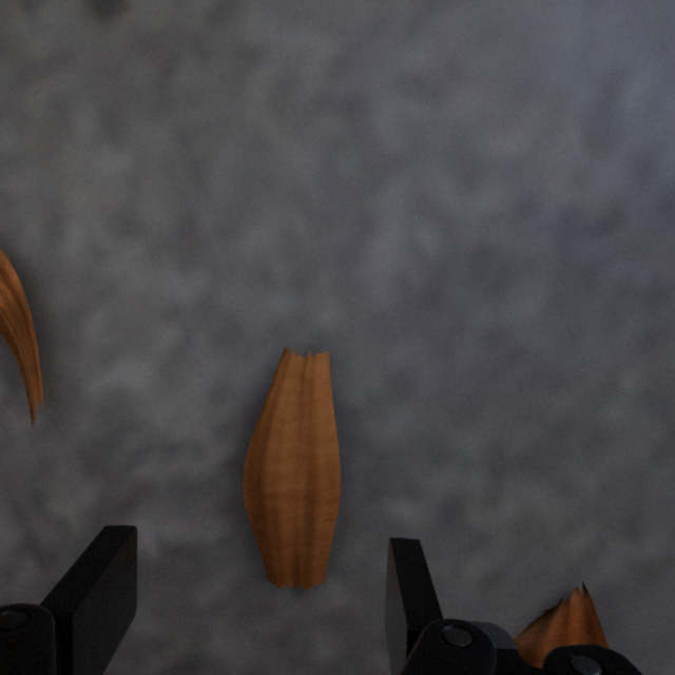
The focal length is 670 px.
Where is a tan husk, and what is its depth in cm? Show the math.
Location: (287, 449)
Edge pixels: (291, 353), (291, 586)
Size in pixels = 586 - 353 = 233 px
Physical size ≈ 7.2 cm
Distance from the camera = focal length * physical size / size in pixels = 670 * 7.2 / 233 = 20.7 cm
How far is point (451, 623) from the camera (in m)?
0.109
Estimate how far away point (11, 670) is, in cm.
9.2
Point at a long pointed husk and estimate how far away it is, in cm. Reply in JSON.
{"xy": [21, 341], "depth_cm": 19.6}
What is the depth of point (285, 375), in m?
0.199
